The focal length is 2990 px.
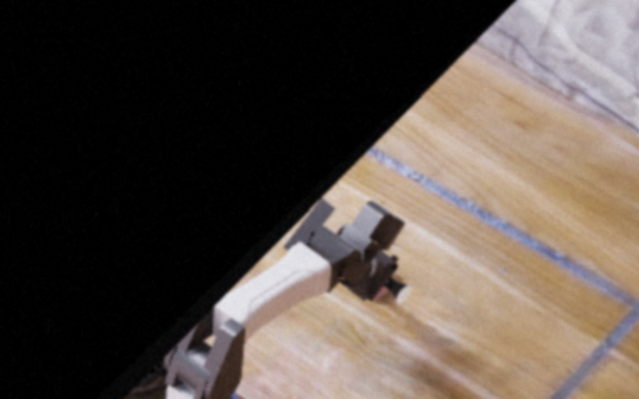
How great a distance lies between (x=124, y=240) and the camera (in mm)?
2661

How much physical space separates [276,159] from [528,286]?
1883 mm

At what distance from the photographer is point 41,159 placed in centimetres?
272.7

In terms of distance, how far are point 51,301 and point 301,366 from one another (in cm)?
188.5

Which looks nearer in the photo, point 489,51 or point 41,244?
point 41,244

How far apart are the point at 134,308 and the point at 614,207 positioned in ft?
6.868

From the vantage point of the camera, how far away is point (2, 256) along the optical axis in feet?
8.743

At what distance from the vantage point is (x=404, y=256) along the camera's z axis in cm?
459.9

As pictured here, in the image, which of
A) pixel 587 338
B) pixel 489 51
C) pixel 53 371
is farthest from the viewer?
pixel 489 51

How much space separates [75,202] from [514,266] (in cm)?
194.5

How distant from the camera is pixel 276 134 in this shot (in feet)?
8.910

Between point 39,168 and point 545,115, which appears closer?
point 39,168

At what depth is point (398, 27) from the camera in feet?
9.112

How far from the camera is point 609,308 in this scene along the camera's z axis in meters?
4.498

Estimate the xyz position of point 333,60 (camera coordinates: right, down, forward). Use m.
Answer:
(0.013, -0.129, 2.762)

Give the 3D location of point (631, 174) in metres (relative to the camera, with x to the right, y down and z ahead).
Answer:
(0.486, -0.038, 4.647)

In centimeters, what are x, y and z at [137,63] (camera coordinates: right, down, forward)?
(-16.9, -12.7, 278.5)

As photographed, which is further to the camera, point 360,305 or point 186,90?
point 360,305

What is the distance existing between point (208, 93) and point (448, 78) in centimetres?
207.6

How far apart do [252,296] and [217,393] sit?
140 millimetres

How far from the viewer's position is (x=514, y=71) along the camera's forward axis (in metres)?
4.797

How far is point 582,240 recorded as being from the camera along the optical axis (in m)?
4.580

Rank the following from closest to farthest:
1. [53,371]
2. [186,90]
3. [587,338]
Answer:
1. [53,371]
2. [186,90]
3. [587,338]
